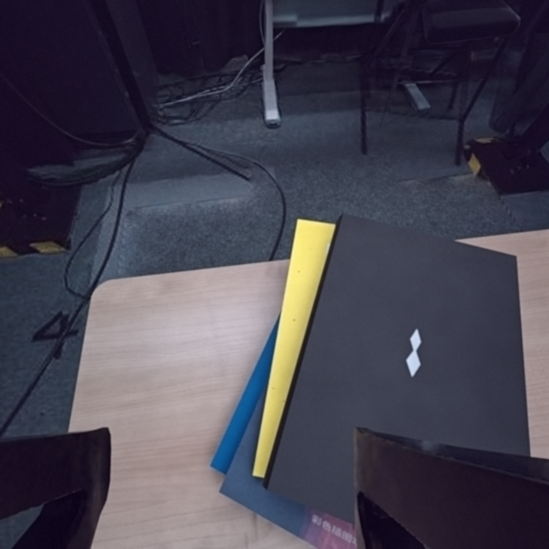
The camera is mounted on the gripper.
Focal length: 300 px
The spot at column 394, row 14 is at a depth of 133 centimeters.
In this image, the depth of the spot at column 366, row 106 is roughly 160 centimeters.
In this image, the depth of the spot at column 242, row 196 is roughly 129 centimeters.
From the viewpoint of this photo, the spot at column 230, row 338 is 31 centimeters away.
The camera sees the spot at column 523, row 362 at a depth of 21 centimeters.
Between the spot at column 539, row 152 and the spot at column 373, row 275, the greater distance from the camera belongs to the spot at column 539, row 152.
